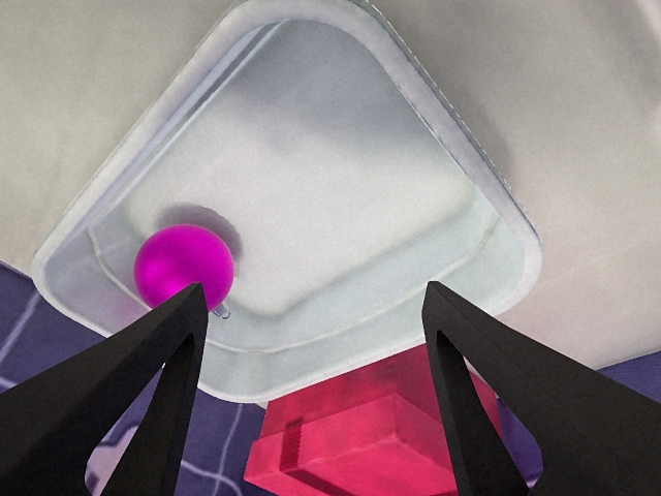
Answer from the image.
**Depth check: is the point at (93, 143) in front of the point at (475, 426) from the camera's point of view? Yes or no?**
No.

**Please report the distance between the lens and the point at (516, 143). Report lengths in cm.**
From the viewpoint of this photo, the point at (516, 143) is 20.1 centimetres away.

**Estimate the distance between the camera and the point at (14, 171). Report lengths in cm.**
By my estimate, the point at (14, 171) is 25.2 centimetres from the camera.

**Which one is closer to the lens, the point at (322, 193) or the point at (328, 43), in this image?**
In this photo, of the point at (322, 193) and the point at (328, 43), the one closer to the camera is the point at (328, 43).

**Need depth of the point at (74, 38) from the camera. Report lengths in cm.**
The depth of the point at (74, 38) is 19.3 centimetres.

